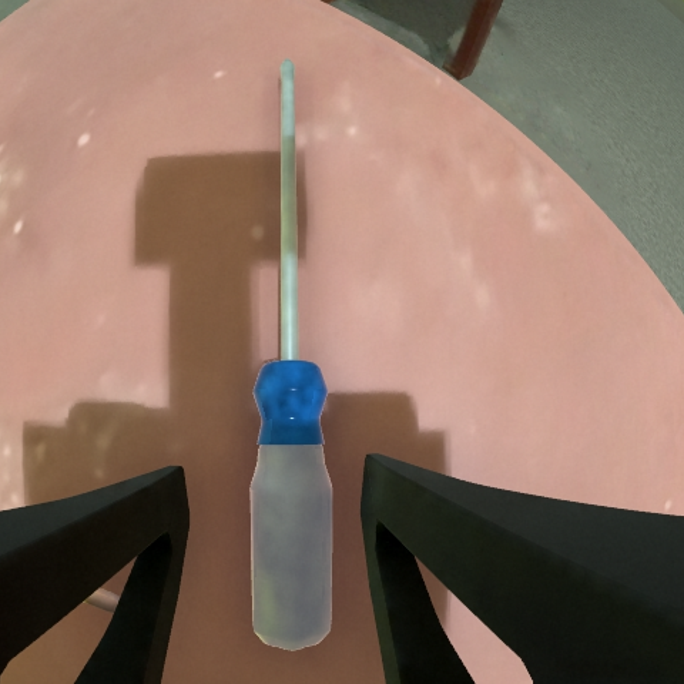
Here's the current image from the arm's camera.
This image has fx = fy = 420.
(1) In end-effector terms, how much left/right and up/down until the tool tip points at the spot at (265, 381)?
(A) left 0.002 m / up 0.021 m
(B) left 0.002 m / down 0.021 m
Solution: (A)
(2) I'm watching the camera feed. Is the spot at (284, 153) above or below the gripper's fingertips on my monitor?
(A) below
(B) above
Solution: (B)
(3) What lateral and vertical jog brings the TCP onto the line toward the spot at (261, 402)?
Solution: left 0.002 m / up 0.016 m
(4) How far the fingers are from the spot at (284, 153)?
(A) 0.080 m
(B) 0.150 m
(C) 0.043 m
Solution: (A)
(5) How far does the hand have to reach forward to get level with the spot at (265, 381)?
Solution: 0.007 m
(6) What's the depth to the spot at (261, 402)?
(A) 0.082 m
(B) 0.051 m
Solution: (A)
